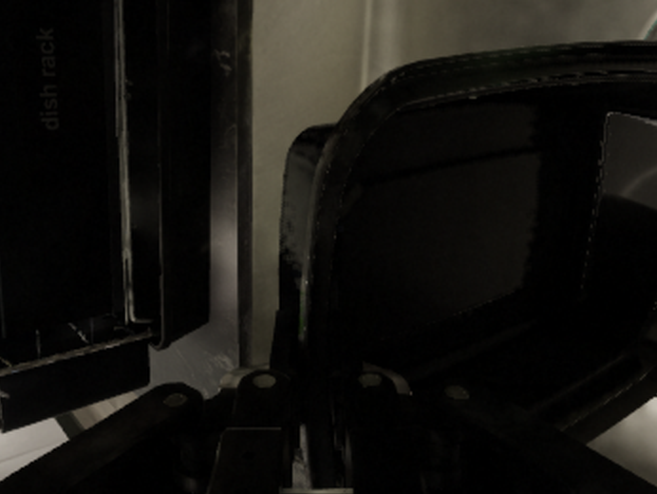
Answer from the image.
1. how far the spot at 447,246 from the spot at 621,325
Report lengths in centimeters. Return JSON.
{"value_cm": 11.6}
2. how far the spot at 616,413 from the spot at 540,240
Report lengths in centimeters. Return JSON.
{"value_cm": 8.0}
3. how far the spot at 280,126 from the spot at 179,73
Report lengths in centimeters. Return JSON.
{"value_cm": 8.4}
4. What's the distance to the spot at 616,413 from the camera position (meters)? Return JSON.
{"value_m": 0.278}
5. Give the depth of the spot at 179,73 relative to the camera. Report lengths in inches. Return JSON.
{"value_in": 17.3}
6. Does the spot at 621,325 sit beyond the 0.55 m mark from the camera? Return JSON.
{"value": false}
